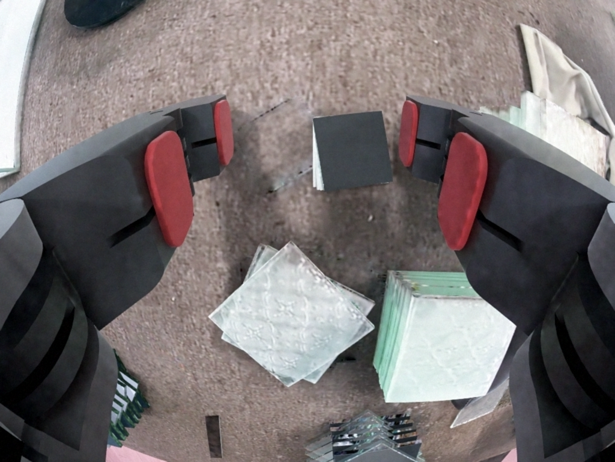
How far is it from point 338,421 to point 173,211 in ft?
0.874

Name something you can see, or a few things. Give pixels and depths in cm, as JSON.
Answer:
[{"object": "dark rectangular strip", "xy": [212, 423], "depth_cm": 24.5}]

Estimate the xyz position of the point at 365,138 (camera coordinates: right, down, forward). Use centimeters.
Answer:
(3.7, -5.9, 16.8)

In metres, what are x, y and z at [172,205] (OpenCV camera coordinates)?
(-0.040, -0.008, 0.075)

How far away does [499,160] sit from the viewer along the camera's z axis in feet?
0.173

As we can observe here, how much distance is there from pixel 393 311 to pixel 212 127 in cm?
16.6

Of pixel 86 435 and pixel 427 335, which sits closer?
pixel 86 435

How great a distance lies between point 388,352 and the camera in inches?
7.24

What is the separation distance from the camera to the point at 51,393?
0.087ft

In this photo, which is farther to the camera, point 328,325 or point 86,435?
point 328,325

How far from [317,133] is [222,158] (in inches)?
2.60

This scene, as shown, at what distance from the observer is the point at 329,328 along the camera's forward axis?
0.639 ft

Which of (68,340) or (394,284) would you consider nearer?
(68,340)

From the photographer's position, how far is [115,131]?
0.235ft

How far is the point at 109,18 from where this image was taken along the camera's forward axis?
15.9 centimetres

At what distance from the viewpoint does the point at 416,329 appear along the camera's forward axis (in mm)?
156

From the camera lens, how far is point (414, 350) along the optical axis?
160mm

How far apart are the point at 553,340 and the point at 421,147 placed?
0.108 metres
